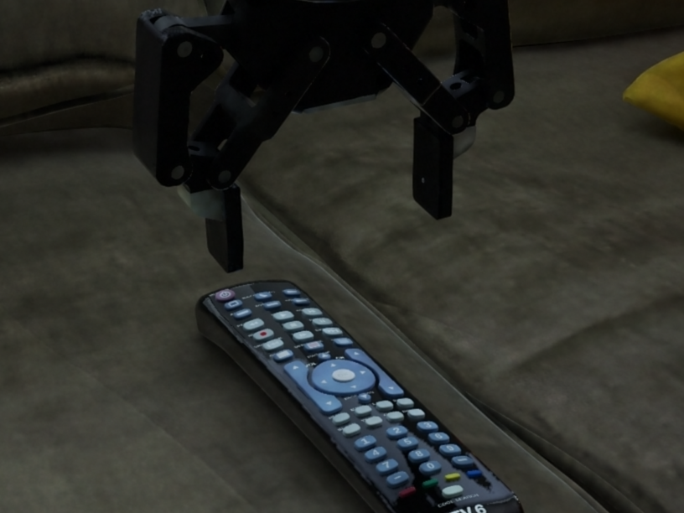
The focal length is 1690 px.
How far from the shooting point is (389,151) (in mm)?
940

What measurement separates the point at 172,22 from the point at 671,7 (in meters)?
0.60

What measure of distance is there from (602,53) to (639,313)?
343mm

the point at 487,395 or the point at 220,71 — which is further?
the point at 220,71

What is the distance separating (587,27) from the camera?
1102 millimetres

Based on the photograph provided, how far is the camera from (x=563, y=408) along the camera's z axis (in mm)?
729

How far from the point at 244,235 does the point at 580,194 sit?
0.18 meters

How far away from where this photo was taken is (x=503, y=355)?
2.530ft

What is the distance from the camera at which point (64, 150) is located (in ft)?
3.17

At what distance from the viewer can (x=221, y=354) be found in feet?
2.45

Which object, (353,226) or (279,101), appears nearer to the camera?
(279,101)

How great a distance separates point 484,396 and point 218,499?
0.524ft

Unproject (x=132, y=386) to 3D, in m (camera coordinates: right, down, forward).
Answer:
(-0.090, 0.055, 0.724)

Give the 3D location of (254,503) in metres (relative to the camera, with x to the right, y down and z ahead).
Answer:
(-0.033, 0.094, 0.645)

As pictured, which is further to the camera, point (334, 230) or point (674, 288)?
point (334, 230)

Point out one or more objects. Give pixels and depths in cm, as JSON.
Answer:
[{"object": "black remote", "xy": [345, 411], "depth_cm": 66.6}]

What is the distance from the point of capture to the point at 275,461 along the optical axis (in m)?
0.67

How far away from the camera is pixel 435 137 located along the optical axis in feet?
2.19
